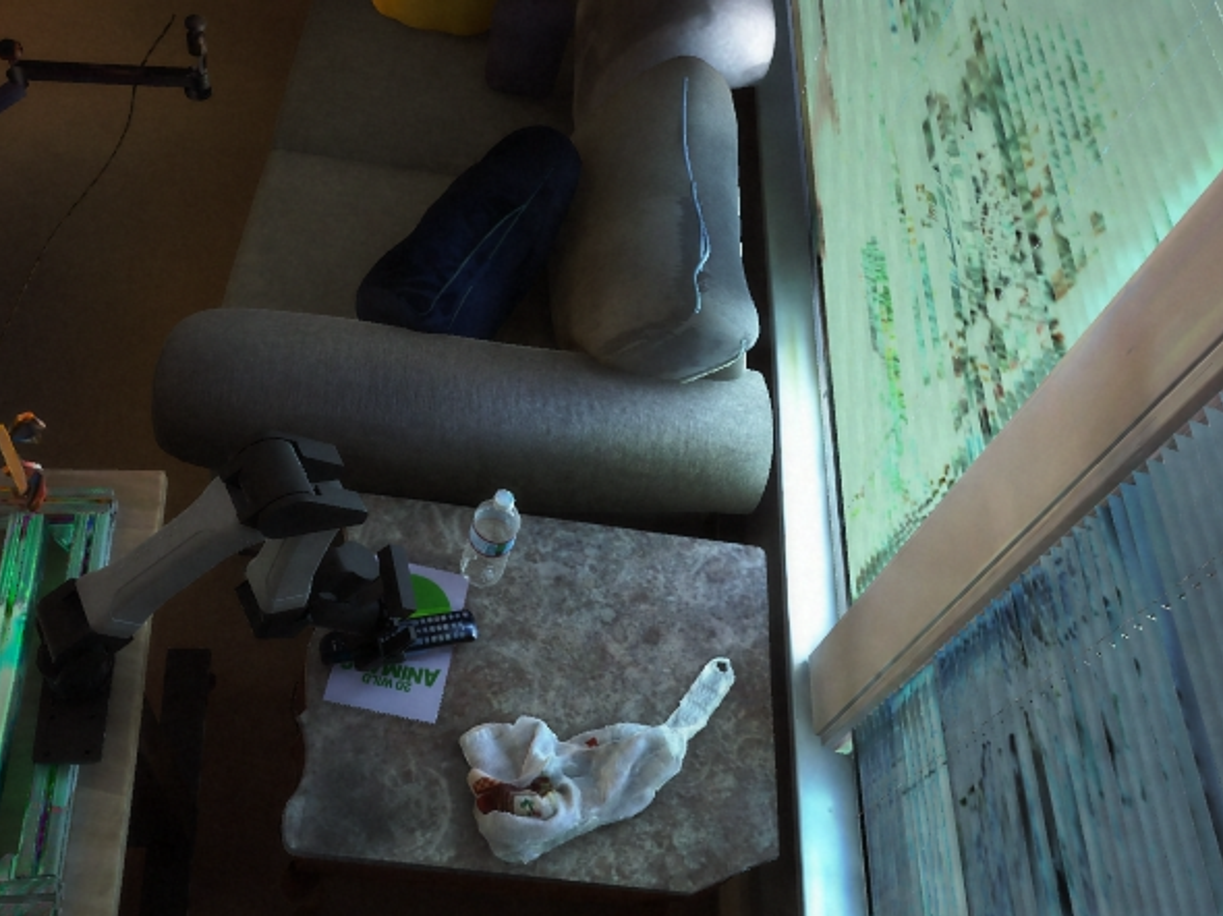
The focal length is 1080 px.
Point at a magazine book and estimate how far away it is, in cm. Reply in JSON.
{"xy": [384, 691], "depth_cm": 145.7}
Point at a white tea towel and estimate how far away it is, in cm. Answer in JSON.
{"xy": [523, 821], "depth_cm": 131.9}
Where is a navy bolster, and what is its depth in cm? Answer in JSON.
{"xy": [471, 289], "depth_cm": 168.1}
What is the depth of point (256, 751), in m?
1.96
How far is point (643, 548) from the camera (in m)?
1.65
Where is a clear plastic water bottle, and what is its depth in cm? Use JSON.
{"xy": [477, 570], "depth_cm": 151.9}
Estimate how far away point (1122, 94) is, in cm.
109.0
